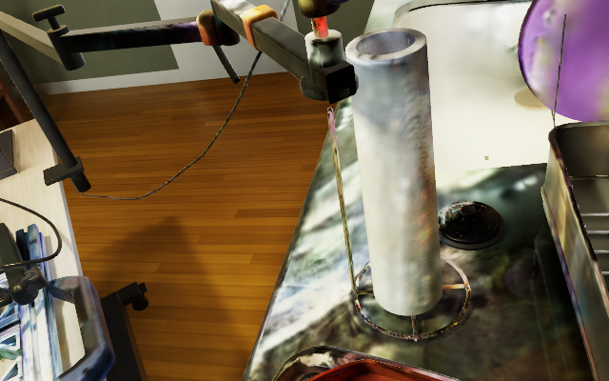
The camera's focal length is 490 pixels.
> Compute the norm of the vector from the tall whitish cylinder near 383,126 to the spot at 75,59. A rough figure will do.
Around 0.39 m.
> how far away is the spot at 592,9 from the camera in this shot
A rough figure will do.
Around 0.49 m.
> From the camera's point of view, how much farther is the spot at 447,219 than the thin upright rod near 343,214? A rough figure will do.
Around 0.14 m.
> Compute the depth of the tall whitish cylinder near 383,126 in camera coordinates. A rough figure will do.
Around 0.38 m.
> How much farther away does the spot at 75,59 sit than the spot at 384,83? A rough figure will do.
Around 0.20 m.
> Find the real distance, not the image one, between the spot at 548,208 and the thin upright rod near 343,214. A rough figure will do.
Around 0.25 m.
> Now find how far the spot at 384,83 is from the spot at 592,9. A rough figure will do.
Around 0.29 m.
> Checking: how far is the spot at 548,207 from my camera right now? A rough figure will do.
Around 0.54 m.
